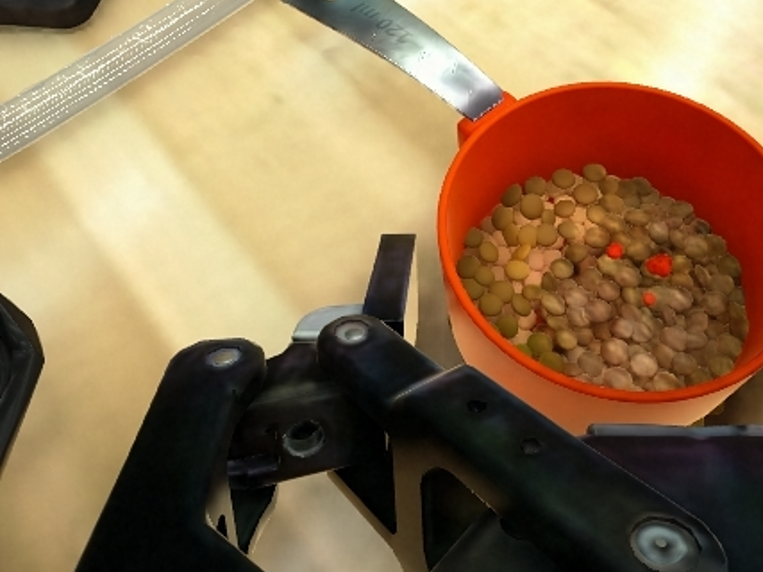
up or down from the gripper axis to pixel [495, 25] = Up.
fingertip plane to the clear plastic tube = 6.3 cm.
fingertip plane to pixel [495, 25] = 7.3 cm.
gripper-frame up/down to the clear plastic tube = 4.9 cm up.
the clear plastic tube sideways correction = 11.2 cm left.
